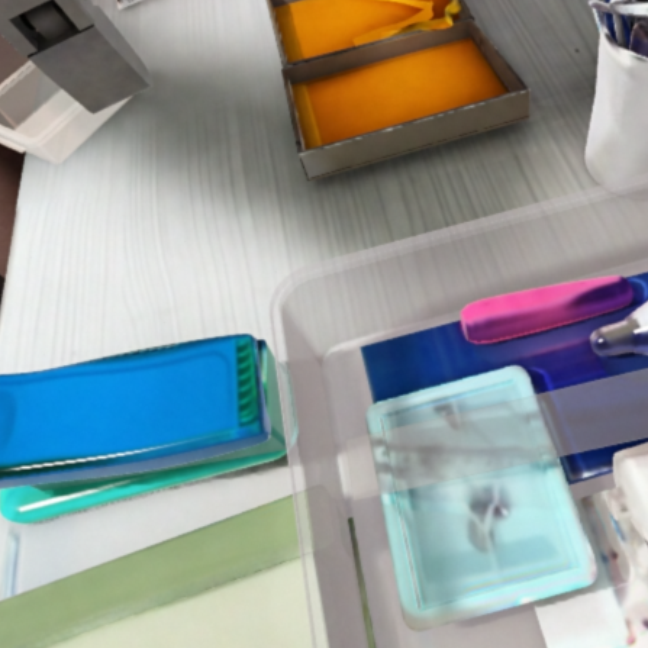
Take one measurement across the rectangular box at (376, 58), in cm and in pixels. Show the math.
Actual span ≈ 17.9 cm
Edge pixels: (284, 84), (480, 29)
Span in the image = √((480 - 284)² + (84 - 29)²) = 204 px
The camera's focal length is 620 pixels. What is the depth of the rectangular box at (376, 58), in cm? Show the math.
Distance from the camera = focal length · actual span / span in the image = 620 · 17.9 / 204 = 54.4 cm
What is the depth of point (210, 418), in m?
0.32
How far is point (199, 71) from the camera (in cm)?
59.3
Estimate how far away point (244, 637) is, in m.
0.29
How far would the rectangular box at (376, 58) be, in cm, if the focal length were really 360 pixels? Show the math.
Distance from the camera = focal length · actual span / span in the image = 360 · 17.9 / 204 = 31.6 cm
